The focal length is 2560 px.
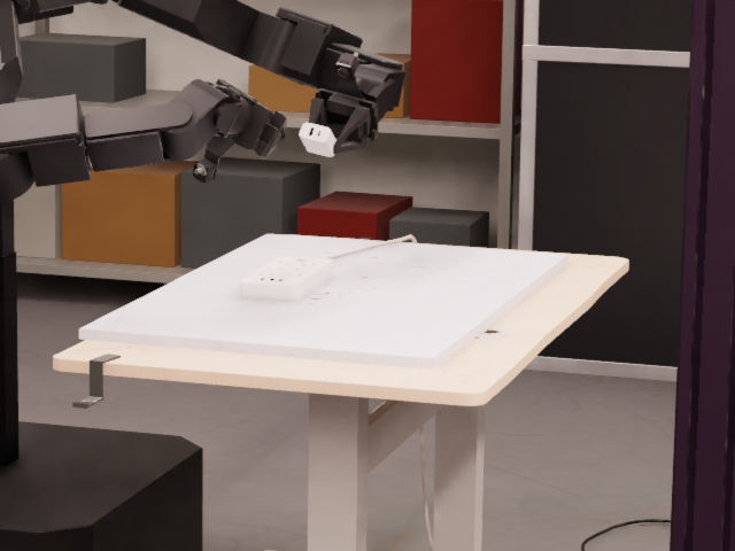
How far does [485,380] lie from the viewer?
3323 mm

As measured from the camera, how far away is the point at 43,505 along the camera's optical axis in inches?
157.14

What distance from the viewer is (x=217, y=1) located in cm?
422.3

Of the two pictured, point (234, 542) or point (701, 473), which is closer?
point (701, 473)

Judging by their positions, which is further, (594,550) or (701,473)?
(594,550)

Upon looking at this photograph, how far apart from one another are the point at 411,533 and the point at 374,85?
1.059 meters

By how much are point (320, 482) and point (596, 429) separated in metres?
2.086

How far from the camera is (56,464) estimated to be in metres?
4.230

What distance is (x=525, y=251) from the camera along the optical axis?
414.3cm

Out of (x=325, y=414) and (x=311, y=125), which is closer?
(x=325, y=414)

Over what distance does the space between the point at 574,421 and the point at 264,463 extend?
75.9cm

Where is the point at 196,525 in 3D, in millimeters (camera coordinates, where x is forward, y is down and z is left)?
(4346, 424, 289)

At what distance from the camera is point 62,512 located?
395.6 cm

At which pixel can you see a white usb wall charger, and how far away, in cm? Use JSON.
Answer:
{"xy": [314, 141], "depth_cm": 387.9}

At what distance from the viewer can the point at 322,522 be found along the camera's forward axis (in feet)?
11.481

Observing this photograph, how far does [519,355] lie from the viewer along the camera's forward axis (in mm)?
3471

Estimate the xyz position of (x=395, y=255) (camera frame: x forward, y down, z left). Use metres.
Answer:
(4.096, -0.032, -0.045)

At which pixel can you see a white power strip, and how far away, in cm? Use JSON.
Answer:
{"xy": [306, 272], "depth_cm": 380.7}

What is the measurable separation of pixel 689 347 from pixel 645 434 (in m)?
2.990
